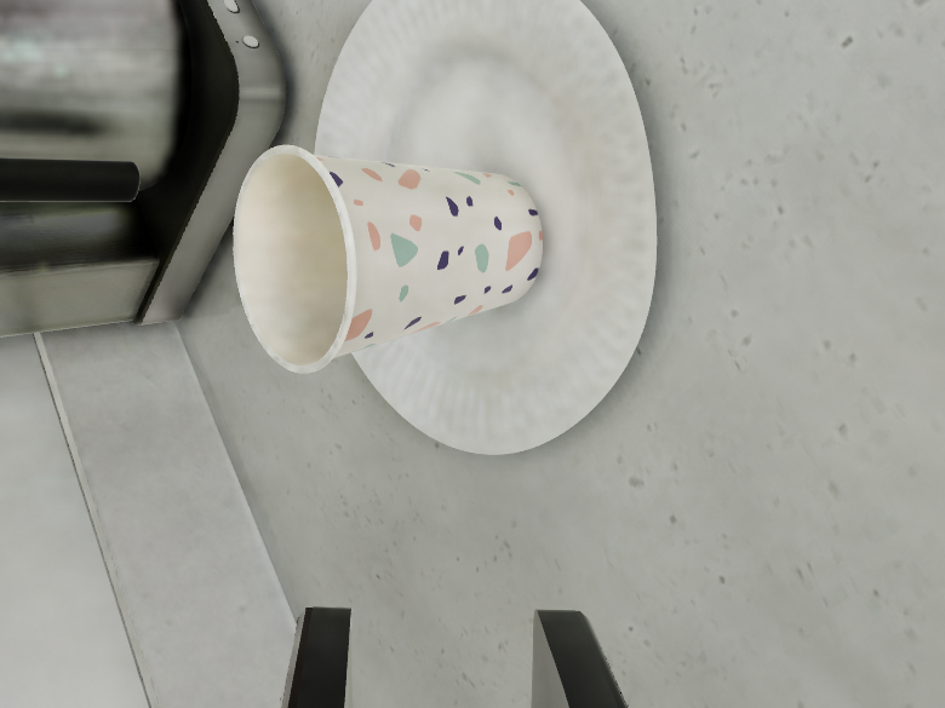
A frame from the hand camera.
What's the fingertip-to-target distance if the target is the speckled paper cup at (413, 249), in metres? Number only.
Answer:
0.223
what's the forward distance to the white plate at (484, 41) from the fingertips along the approach axis
(Unit: metres) Number only.
Answer:
0.293
To point the jaws dead-on at the white plate at (484, 41), how much should they move horizontally and vertically in the end effector's frame, in metres?
Answer:
right: 0.041; up: 0.124
